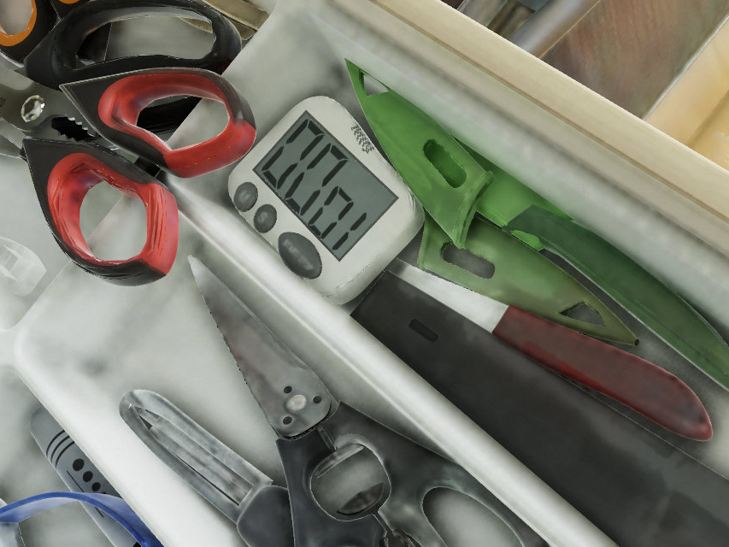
- distance the black blade guard located at (452, 356) to the knife cover located at (536, 282): 41 mm
- depth reading for the spot at pixel (543, 345): 406 mm
- depth at the knife cover located at (536, 282): 419 mm
- the black scissors located at (298, 412) distance to camera: 435 mm
- further back: the digital kitchen timer located at (282, 193) or the open kitchen drawer located at (701, 197): the digital kitchen timer
- the black blade guard located at (452, 356) z distance from camera: 422 mm
- dist the black handled utensil located at (262, 529) to the open kitchen drawer located at (701, 197): 200 mm
- the green utensil located at (456, 181) observed depth: 441 mm
